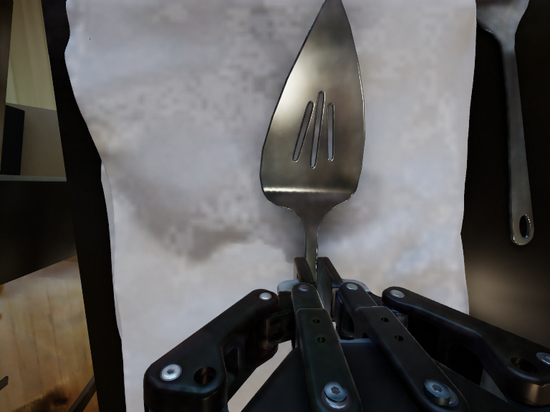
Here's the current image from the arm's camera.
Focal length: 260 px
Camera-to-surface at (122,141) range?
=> The surface at (122,141) sits about 151 millimeters away.
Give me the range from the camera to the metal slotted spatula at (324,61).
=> 128 millimeters, roughly.
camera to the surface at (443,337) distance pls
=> The camera is 99 millimeters from the surface at (443,337).
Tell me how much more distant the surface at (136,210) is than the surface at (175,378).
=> By about 90 millimeters.
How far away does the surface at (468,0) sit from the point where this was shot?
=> Estimated at 155 millimeters.
